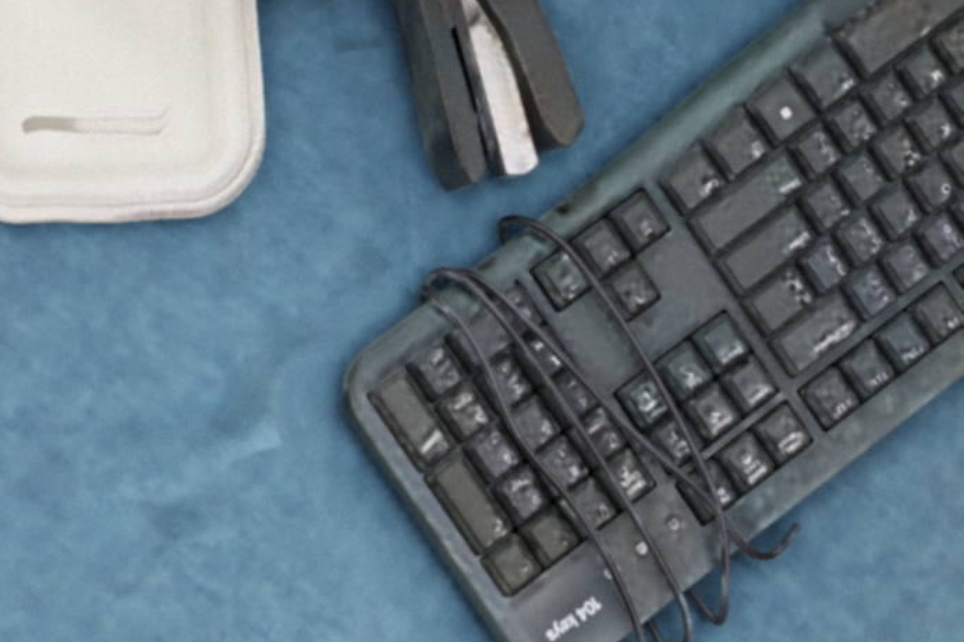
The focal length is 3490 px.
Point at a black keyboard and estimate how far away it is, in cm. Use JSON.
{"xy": [637, 334], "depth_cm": 135.0}
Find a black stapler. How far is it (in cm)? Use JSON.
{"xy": [484, 10], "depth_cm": 133.6}
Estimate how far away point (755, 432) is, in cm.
135.7
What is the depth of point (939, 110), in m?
1.383
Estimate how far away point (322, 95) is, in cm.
134.1
